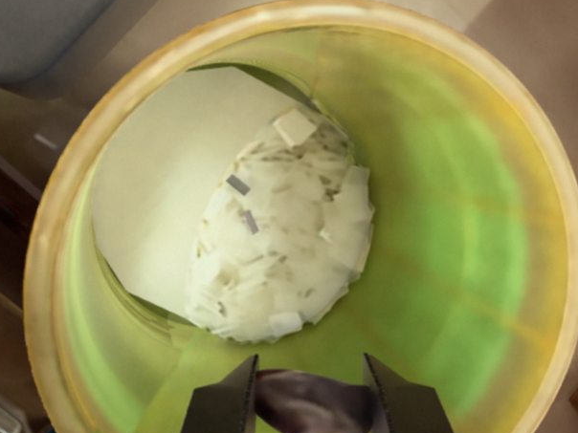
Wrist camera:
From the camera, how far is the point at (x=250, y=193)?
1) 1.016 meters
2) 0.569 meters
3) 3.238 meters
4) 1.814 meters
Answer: 2)
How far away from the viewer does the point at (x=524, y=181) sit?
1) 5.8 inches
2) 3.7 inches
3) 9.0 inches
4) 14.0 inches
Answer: 4)
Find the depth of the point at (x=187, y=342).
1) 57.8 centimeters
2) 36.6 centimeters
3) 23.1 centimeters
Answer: 1)
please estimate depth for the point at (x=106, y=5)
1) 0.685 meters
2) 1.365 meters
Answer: 1)
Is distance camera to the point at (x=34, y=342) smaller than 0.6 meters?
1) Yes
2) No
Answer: 1)
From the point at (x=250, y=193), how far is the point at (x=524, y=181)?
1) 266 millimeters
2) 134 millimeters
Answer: 1)
